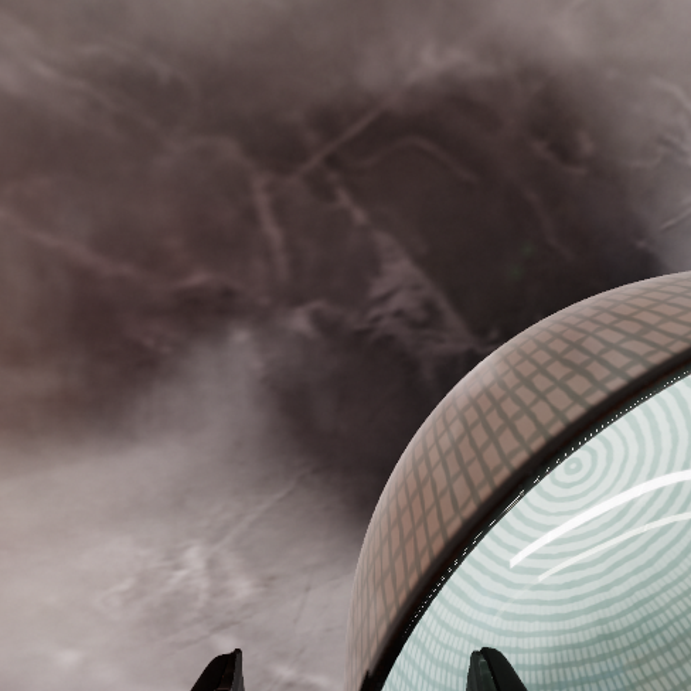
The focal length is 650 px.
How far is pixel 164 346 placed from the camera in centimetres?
11.3

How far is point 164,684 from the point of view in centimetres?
14.9

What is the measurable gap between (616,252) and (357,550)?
82 millimetres

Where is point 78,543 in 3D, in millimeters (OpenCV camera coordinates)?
(-51, 37, 128)

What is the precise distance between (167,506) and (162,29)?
0.278 feet

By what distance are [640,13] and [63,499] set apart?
132 mm

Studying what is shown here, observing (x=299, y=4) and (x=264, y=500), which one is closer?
(x=299, y=4)

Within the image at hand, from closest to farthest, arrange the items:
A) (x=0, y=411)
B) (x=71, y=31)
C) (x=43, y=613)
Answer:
(x=71, y=31) < (x=0, y=411) < (x=43, y=613)

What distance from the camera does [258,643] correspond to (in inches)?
5.89

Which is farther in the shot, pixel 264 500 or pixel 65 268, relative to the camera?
pixel 264 500

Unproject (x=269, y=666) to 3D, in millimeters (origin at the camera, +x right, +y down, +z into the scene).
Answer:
(-17, 73, 154)

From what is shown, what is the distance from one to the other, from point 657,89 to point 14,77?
0.103 m

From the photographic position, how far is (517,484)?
6.1 centimetres

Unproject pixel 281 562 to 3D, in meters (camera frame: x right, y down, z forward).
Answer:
(-0.013, 0.046, 0.140)

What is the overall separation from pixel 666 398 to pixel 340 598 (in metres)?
0.082

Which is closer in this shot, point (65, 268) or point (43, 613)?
point (65, 268)

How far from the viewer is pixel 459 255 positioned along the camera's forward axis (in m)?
0.117

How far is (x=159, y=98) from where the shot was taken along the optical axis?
95mm

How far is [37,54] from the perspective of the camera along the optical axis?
0.294ft

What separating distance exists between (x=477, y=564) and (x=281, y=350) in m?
0.057

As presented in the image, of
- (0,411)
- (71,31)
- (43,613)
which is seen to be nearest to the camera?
(71,31)

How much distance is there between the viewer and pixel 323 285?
0.374ft

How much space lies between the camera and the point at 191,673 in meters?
0.149
